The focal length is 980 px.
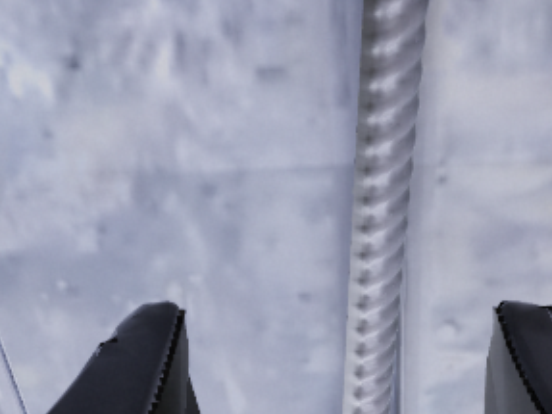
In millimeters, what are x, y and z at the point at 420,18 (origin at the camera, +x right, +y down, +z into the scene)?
(27, -35, 185)

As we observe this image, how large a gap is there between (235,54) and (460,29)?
4.6 centimetres

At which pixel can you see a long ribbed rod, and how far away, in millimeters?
(374, 220), 214 millimeters

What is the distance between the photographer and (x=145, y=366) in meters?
0.074

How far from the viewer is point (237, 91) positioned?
210 millimetres

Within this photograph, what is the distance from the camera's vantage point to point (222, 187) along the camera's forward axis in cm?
22.5

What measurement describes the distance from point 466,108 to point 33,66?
3.57 inches

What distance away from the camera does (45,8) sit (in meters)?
0.200

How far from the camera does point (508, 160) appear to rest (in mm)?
215

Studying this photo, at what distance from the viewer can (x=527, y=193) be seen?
0.724ft

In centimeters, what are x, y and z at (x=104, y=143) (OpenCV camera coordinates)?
(-3.7, -1.4, 21.9)

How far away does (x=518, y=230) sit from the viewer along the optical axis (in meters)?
0.227

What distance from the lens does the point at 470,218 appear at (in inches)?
8.88
